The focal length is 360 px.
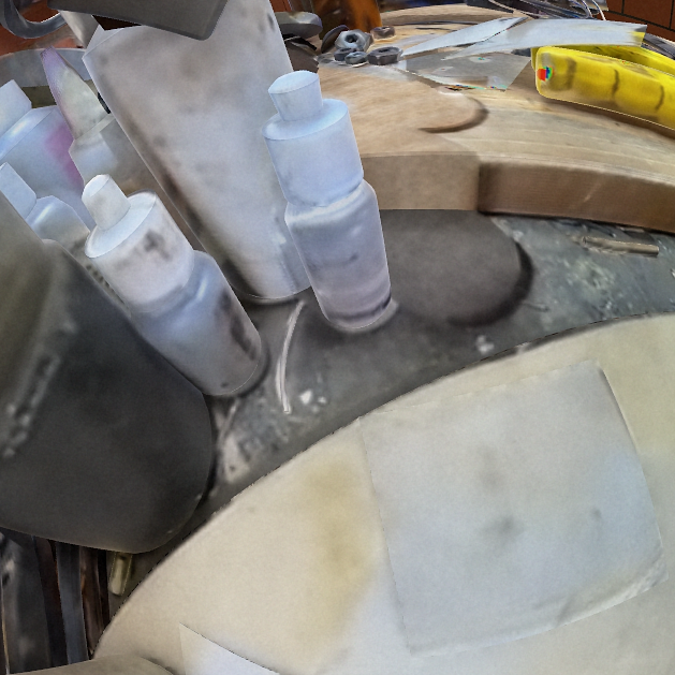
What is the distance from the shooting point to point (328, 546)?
6.8 cm

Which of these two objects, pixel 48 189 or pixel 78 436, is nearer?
pixel 78 436

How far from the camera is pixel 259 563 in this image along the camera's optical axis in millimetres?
69

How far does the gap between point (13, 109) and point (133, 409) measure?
0.392 ft

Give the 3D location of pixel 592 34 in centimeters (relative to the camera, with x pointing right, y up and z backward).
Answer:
(11.1, 13.1, -8.5)

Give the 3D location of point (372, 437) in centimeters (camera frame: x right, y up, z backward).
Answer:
(0.8, -2.2, -7.7)

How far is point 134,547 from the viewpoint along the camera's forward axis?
0.247ft

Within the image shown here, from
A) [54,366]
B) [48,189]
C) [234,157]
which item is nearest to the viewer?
[54,366]

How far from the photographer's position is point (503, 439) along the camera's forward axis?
0.228 ft

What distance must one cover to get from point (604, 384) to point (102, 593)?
16.2 centimetres

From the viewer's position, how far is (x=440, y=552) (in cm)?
6.1

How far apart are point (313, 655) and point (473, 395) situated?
0.228 feet

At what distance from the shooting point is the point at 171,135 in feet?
0.20

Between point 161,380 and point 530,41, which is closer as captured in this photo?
point 161,380

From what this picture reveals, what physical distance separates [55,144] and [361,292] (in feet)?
0.40

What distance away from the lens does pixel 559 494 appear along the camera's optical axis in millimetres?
60

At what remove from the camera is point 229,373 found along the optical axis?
0.315ft
